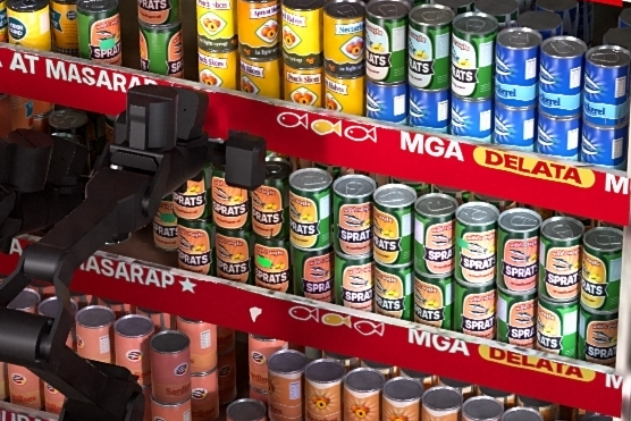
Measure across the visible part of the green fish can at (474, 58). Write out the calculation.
Real size ≈ 10.4 cm
Edge pixels: (474, 11), (474, 100)
Size in the image = 100 - 11 = 89 px
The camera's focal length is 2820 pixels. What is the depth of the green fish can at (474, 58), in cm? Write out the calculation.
Depth = focal length × real size / size in the image = 2820 × 10.4 / 89 = 329.5 cm
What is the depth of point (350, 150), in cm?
334.7
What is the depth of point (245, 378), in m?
3.89
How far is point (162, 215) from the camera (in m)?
3.63
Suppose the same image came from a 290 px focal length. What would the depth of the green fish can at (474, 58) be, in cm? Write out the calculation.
Depth = focal length × real size / size in the image = 290 × 10.4 / 89 = 33.9 cm
